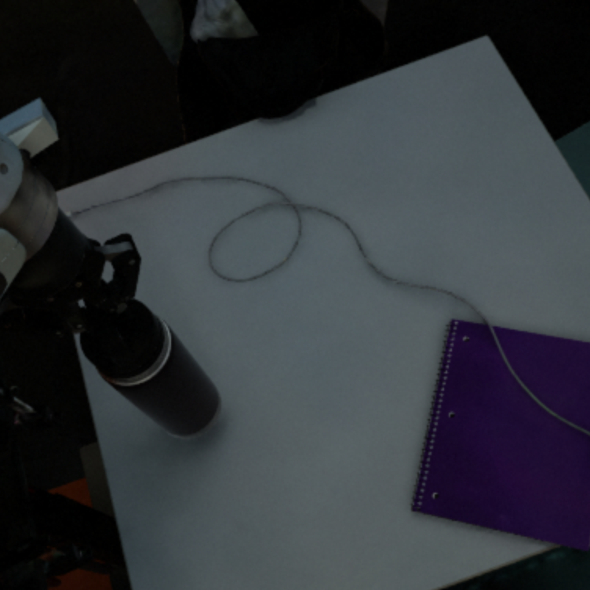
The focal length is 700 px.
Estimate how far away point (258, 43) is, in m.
1.157
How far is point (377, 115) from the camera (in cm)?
109.3
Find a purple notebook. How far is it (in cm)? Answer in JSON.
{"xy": [504, 485], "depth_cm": 85.0}
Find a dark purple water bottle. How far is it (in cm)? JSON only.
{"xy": [178, 405], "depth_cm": 78.2}
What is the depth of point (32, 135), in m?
0.530
